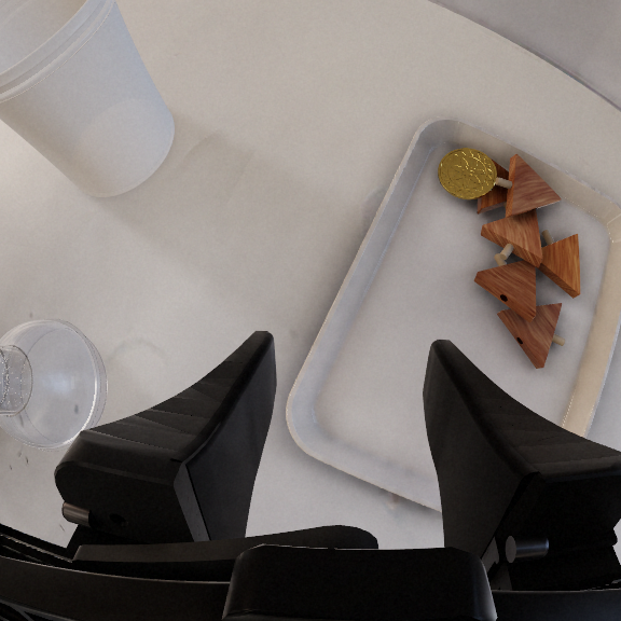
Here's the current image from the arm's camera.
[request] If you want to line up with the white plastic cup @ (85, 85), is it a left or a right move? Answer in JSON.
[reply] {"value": "left"}
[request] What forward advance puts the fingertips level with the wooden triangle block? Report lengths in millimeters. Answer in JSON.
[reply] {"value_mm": 136}
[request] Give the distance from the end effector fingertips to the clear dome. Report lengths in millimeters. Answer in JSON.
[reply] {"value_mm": 179}
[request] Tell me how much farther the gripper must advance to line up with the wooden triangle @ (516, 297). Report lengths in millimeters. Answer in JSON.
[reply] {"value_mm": 110}
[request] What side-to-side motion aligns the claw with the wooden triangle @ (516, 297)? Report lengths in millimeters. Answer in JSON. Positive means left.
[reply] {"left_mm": -97}
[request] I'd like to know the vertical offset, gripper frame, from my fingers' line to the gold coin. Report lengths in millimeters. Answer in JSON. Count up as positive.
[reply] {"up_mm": 36}
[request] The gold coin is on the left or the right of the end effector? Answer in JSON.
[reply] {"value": "right"}
